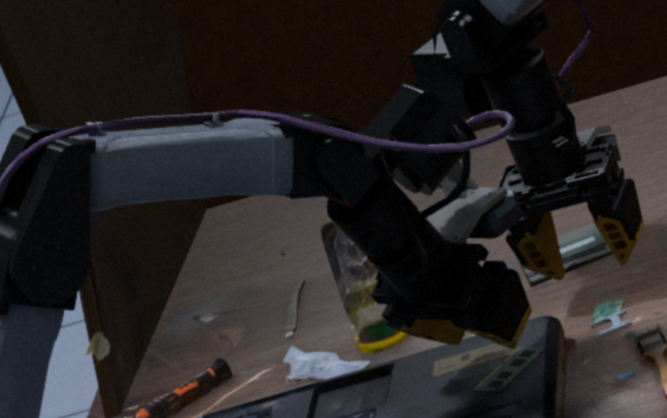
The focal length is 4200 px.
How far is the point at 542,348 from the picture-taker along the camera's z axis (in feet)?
11.39

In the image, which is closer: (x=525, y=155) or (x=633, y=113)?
(x=525, y=155)

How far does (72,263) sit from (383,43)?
2.883 feet

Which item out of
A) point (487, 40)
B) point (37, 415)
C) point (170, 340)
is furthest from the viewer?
point (170, 340)

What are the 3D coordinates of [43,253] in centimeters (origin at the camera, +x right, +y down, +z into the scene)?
(-21.9, 3.4, 317.0)

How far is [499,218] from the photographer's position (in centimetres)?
341.3

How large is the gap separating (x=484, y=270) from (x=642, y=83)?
0.66 metres

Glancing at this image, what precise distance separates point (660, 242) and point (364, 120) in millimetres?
477

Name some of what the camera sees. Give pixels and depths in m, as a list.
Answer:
- white crumpled tissue (324, 362): 3.678 m
- green ram module (515, 368): 3.457 m

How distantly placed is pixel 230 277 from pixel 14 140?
0.73m

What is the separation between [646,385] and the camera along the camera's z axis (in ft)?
11.21

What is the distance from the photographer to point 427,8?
3981mm

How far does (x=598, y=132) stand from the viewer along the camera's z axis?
11.722 feet

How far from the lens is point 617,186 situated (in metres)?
3.52

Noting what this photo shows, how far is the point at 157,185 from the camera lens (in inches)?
127.03

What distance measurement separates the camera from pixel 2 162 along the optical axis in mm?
3234

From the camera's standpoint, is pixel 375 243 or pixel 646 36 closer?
pixel 375 243

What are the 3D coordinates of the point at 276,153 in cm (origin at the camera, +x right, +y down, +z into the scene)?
(-4.5, -4.3, 326.0)
